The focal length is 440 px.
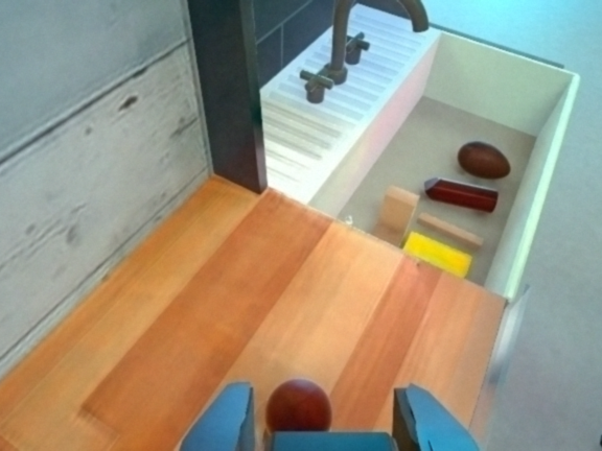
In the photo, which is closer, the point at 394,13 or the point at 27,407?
the point at 27,407

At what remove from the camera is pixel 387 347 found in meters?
0.284

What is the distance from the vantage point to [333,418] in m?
0.256

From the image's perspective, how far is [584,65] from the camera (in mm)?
1537

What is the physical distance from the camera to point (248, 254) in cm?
32.4

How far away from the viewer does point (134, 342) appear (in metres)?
0.279

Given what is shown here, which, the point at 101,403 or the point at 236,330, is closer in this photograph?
the point at 101,403

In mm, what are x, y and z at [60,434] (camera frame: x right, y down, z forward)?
(-131, 114, 245)

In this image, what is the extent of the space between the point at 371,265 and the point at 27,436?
23.0 cm

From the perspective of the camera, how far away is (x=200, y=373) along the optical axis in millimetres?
269

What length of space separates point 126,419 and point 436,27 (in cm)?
53.3

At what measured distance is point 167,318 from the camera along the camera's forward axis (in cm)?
29.0

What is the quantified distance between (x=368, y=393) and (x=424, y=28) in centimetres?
29.9

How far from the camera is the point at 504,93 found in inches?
21.79

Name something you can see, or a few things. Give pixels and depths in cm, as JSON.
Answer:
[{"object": "dark brown egg", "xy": [482, 165], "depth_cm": 48.8}, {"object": "thin light wooden stick", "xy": [470, 241], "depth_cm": 44.5}]

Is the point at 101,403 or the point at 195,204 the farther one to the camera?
the point at 195,204

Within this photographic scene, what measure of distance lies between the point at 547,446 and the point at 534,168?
55.9 cm

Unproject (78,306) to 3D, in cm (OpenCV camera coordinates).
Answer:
(-14.4, 5.3, 29.3)
